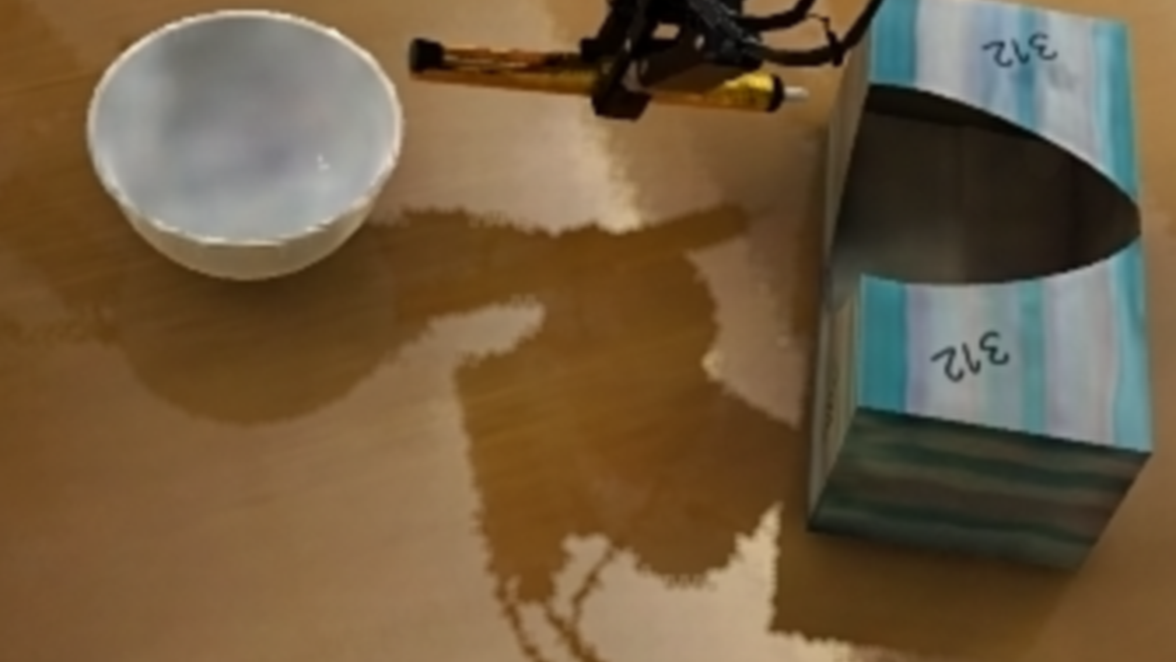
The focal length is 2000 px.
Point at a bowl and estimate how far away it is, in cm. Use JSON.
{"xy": [211, 152], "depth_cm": 88.4}
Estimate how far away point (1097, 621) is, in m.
0.83
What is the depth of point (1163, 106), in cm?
101.3
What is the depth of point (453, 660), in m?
0.77
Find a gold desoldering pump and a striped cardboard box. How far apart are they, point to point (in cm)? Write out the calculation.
Gold desoldering pump: pixel (579, 68), depth ≈ 85.8 cm
Striped cardboard box: pixel (1051, 425), depth ≈ 76.5 cm
Difference across the image ≈ 23.6 cm
Depth difference = 85.8 - 76.5 = 9.3 cm
Total distance = √(difference across the image² + depth difference²) = √(23.6² + 9.3²) = 25.4 cm
